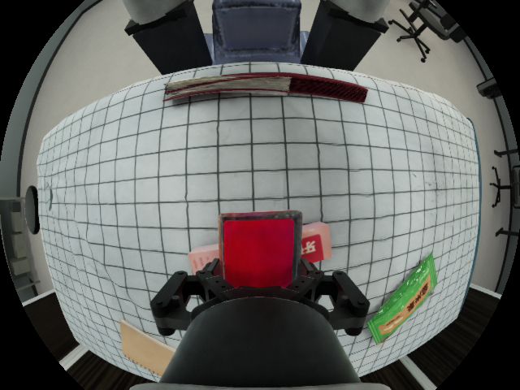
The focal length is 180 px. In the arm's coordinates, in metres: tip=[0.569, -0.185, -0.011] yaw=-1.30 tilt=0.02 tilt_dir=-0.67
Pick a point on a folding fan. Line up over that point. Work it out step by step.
Folding fan: pixel (235, 80)
Spot straight below the gripper: (259, 258)
Gap right in the picture ~ -0.035 m
Gap up in the picture ~ 0.240 m
Picture right, in the arm's axes = (cos(yaw), sin(yaw)) = (cos(-1.30), sin(-1.30)) = (0.267, -0.964)
Picture up, in the arm's axes = (-sin(yaw), cos(yaw)) = (0.964, 0.267)
Move = gap right * picture right + gap up * picture up = -0.035 * (0.267, -0.964) + 0.240 * (0.964, 0.267) = (0.222, 0.098) m
Target = tip + move = (0.569, -0.185) + (0.222, 0.098) = (0.791, -0.087) m
Length of the move = sqrt(0.222**2 + 0.098**2) = 0.243 m
Already lined up (within 0.02 m)? 0.243 >= 0.02, so no
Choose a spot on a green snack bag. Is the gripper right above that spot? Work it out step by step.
Green snack bag: pixel (392, 310)
Spot straight below the gripper: (259, 258)
Gap right in the picture ~ 0.242 m
Gap up in the picture ~ -0.134 m
Picture right, in the arm's axes = (cos(yaw), sin(yaw)) = (cos(-1.30), sin(-1.30)) = (0.267, -0.964)
Picture up, in the arm's axes = (-sin(yaw), cos(yaw)) = (0.964, 0.267)
Move = gap right * picture right + gap up * picture up = 0.242 * (0.267, -0.964) + (-0.134) * (0.964, 0.267) = (-0.065, -0.269) m
Target = tip + move = (0.569, -0.185) + (-0.065, -0.269) = (0.504, -0.454) m
Length of the move = sqrt((-0.065)**2 + (-0.269)**2) = 0.277 m
Lined up (within 0.02 m)? 0.277 >= 0.02, so no
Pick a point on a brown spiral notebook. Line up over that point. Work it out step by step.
Brown spiral notebook: pixel (162, 356)
Spot straight below the gripper: (259, 258)
Gap right in the picture ~ -0.203 m
Gap up in the picture ~ -0.257 m
Picture right, in the arm's axes = (cos(yaw), sin(yaw)) = (cos(-1.30), sin(-1.30)) = (0.267, -0.964)
Picture up, in the arm's axes = (-sin(yaw), cos(yaw)) = (0.964, 0.267)
Move = gap right * picture right + gap up * picture up = -0.203 * (0.267, -0.964) + (-0.257) * (0.964, 0.267) = (-0.302, 0.127) m
Target = tip + move = (0.569, -0.185) + (-0.302, 0.127) = (0.267, -0.058) m
Length of the move = sqrt((-0.302)**2 + 0.127**2) = 0.328 m
Already lined up (within 0.02 m)? 0.328 >= 0.02, so no
